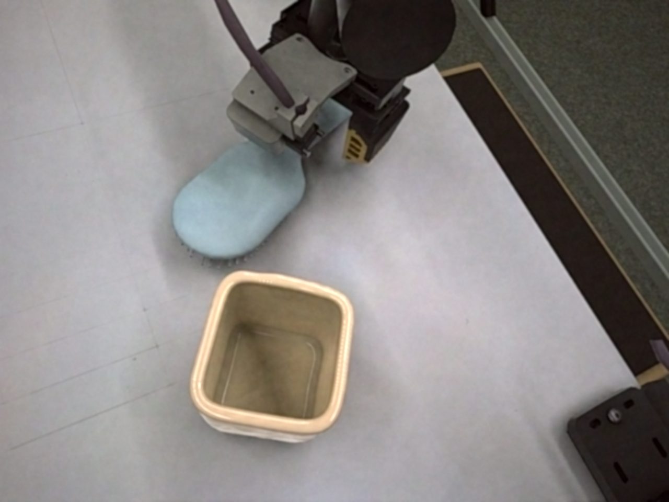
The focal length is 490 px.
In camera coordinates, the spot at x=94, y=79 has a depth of 44.0 centimeters.
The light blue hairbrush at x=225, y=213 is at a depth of 35.3 centimeters.
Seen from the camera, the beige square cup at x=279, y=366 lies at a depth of 35.7 centimeters.
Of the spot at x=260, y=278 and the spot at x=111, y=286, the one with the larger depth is the spot at x=111, y=286.
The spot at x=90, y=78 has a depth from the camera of 43.9 centimeters.
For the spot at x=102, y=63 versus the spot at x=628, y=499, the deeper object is the spot at x=102, y=63.
